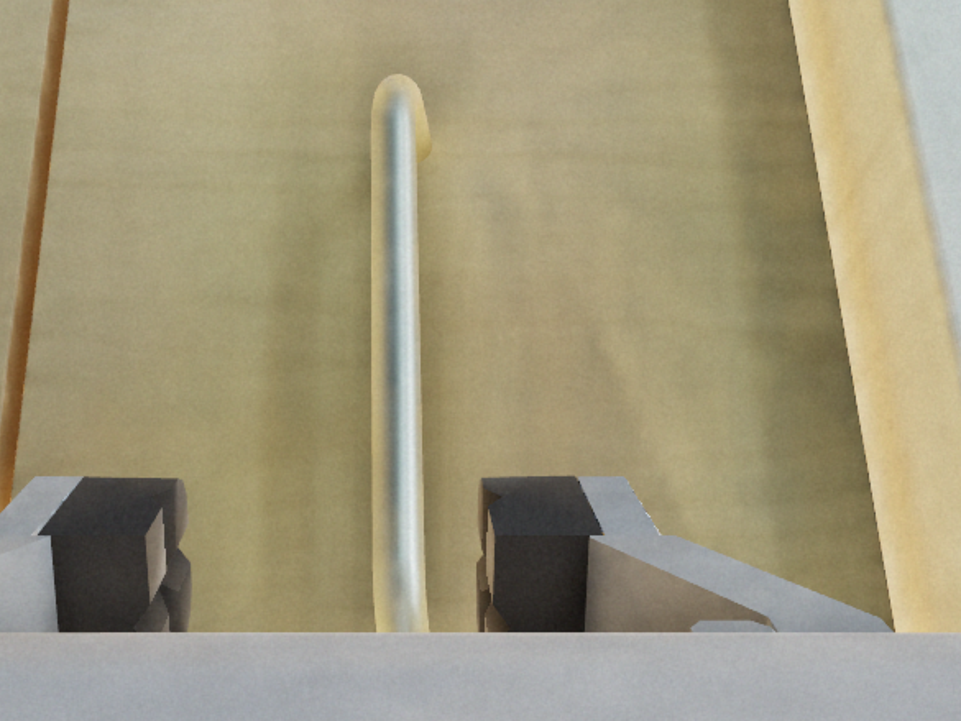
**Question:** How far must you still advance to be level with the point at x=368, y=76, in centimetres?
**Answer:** 11.7 centimetres

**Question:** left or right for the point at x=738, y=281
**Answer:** right

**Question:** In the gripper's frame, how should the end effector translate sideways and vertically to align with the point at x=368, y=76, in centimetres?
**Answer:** right by 0.1 centimetres, then up by 4.9 centimetres

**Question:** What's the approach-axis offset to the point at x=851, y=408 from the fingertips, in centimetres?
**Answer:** 6.6 centimetres

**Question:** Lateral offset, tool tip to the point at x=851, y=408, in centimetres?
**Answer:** right by 8.4 centimetres

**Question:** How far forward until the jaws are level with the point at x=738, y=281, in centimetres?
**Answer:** 8.2 centimetres

